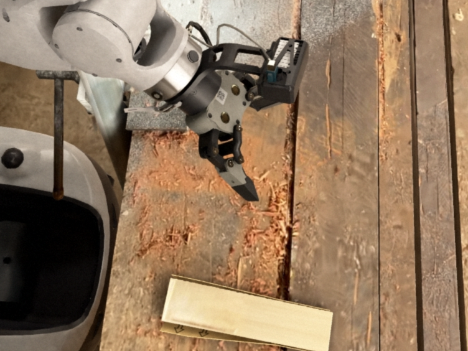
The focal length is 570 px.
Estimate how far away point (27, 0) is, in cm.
54.0
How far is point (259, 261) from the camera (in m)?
0.778
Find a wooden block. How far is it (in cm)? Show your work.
Location: (193, 310)
Endpoints: (164, 302), (329, 335)
Apparent span = sqrt((329 - 164)**2 + (335 - 302)**2) = 168 px
Physical span ~ 21.4 cm
Distance from the camera = focal length * physical span / apparent span = 570 * 21.4 / 168 = 72.6 cm
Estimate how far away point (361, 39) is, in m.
0.871
